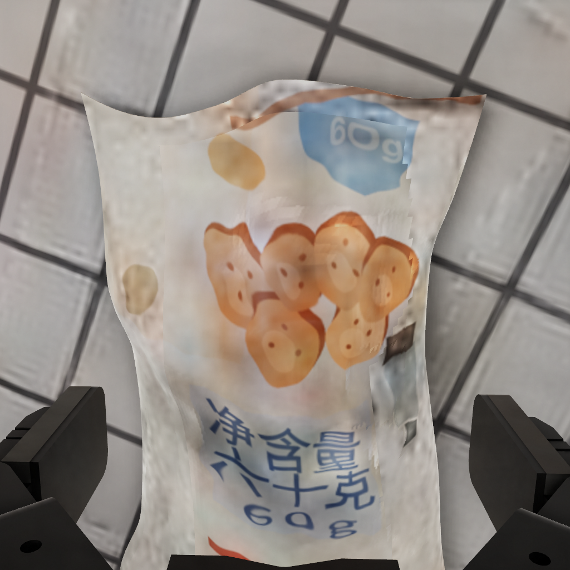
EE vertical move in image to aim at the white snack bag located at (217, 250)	up
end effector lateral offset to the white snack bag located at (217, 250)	18 millimetres left
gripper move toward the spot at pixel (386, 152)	24 millimetres right / 62 millimetres up / 18 millimetres forward
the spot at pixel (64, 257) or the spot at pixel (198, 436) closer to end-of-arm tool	the spot at pixel (198, 436)
